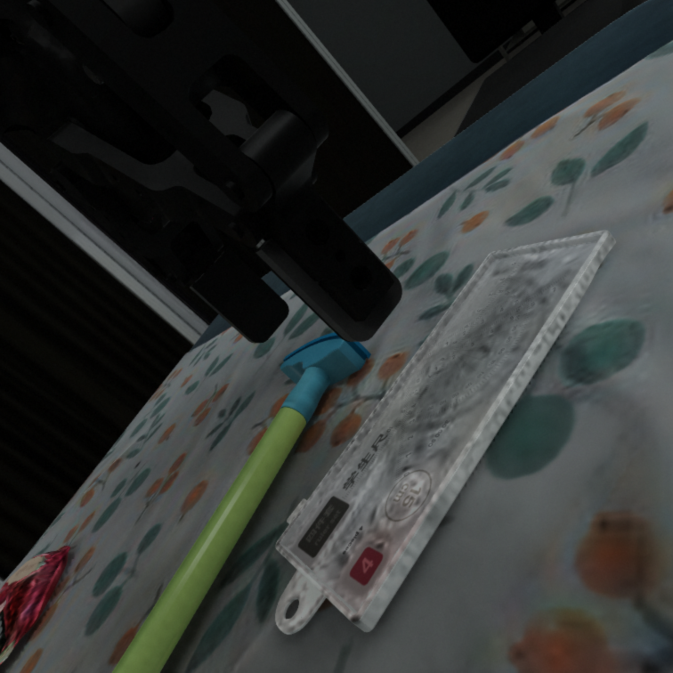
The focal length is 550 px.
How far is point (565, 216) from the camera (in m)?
0.269
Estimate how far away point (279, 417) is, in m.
0.303
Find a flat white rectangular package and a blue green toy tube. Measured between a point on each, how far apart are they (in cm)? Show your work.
Flat white rectangular package: at (418, 454), depth ~ 20.6 cm
Blue green toy tube: at (299, 365), depth ~ 34.6 cm
Gap in the image plane ~ 6.3 cm
Depth gap = 34.6 - 20.6 = 14.0 cm
Total distance = sqrt(gap in the image plane**2 + depth gap**2) = sqrt(6.3**2 + 14.0**2) = 15.4 cm
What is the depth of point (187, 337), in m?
1.022
